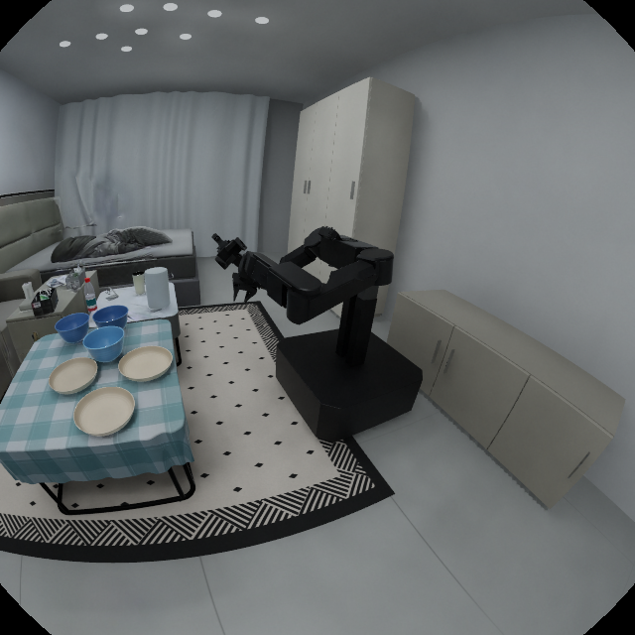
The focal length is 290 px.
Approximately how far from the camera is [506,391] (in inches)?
40.85

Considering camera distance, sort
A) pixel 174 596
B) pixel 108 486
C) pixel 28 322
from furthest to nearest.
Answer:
pixel 28 322 → pixel 108 486 → pixel 174 596

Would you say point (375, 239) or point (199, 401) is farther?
point (375, 239)

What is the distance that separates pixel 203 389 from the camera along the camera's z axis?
1.432m

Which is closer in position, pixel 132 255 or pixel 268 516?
pixel 268 516

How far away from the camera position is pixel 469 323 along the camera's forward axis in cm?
134.9

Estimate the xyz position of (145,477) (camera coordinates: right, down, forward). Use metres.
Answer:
(-0.690, 0.642, 0.873)

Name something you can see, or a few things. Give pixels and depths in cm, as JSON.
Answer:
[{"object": "beige plate", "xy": [108, 402], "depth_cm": 66.7}, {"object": "light grey canister", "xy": [154, 300], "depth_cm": 142.9}, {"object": "blue bowl", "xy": [98, 343], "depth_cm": 86.5}]

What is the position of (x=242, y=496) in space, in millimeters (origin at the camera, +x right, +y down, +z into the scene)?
(-282, 673, 902)

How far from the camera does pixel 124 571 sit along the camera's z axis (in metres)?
0.504

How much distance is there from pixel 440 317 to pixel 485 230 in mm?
685

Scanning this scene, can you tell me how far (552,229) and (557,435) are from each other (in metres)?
1.021

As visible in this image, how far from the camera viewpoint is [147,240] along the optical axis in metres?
2.239

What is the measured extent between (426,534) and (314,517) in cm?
42.9

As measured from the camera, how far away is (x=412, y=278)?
85.77 inches

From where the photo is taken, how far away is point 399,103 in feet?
5.643

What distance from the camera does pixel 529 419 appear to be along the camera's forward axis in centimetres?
92.2

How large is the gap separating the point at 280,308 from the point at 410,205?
55.67 inches
